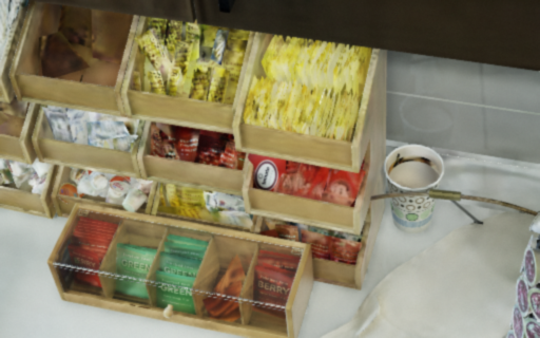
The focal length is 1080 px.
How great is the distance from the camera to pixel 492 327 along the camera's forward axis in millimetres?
1518

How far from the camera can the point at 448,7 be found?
0.974m

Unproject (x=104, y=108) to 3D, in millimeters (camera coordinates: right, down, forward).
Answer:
(-226, -83, 1484)

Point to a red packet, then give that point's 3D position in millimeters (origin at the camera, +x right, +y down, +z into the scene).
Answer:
[166,148], at (-148, -29, 1545)

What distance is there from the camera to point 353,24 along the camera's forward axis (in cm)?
102.2

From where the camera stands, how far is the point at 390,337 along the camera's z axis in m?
1.517

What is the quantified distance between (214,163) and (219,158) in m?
0.010

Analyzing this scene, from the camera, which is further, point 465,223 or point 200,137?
point 465,223

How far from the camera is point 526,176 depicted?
5.206 ft

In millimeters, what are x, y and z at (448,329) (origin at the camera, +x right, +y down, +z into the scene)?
(251, 224, 1521)

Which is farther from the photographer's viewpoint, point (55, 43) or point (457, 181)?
point (457, 181)

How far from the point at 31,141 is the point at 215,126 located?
1.037 ft

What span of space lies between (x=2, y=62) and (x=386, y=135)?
566 mm

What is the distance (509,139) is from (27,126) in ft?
2.291

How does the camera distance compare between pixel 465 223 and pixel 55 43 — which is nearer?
pixel 55 43

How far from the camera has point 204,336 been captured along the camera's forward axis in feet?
5.082

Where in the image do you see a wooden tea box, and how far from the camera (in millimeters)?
(181, 265), 1515 millimeters

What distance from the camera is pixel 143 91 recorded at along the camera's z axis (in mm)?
1492

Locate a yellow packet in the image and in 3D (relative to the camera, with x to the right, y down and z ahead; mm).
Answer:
[217,92], at (-70, -102, 1449)

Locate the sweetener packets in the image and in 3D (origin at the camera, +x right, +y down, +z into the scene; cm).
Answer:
[289, 114], at (2.5, -6.9, 137.8)

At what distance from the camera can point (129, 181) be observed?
5.508 ft
